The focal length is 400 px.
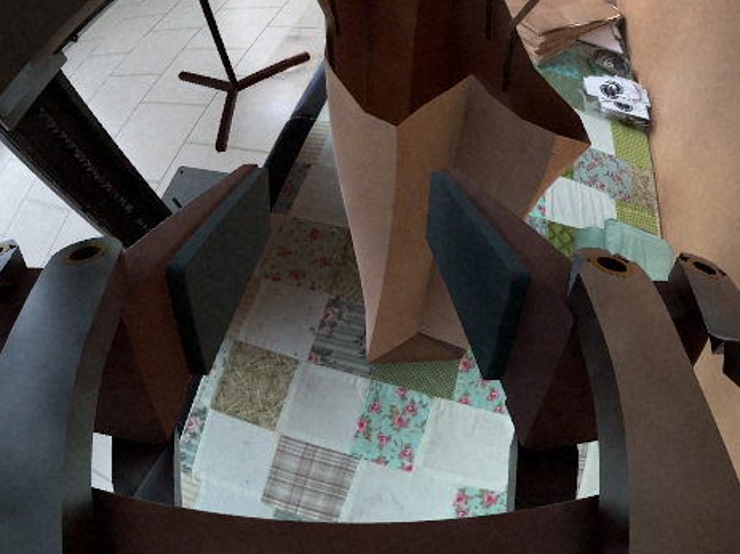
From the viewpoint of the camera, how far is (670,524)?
0.54 inches

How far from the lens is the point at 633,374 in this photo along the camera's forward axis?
0.024 m

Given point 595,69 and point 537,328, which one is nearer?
point 537,328

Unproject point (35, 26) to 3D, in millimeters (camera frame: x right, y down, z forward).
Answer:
(-271, -205, 197)

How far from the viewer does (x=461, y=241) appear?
0.075 m

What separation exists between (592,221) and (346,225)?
0.335m

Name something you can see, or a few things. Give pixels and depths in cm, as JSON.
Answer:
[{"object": "white label", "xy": [619, 106], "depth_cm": 54.3}]

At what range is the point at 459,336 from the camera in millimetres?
348

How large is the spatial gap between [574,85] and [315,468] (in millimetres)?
718

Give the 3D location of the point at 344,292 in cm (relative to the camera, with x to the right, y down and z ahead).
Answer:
(-2.9, 1.8, 46.0)

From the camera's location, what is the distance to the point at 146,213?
0.789 m

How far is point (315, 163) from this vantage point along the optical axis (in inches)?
21.02

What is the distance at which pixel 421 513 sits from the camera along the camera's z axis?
363 millimetres

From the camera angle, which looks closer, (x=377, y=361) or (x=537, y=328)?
(x=537, y=328)

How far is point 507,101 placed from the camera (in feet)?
0.683

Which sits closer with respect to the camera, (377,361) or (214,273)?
(214,273)

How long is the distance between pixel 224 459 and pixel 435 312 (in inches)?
10.98

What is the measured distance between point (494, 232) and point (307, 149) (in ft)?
1.715
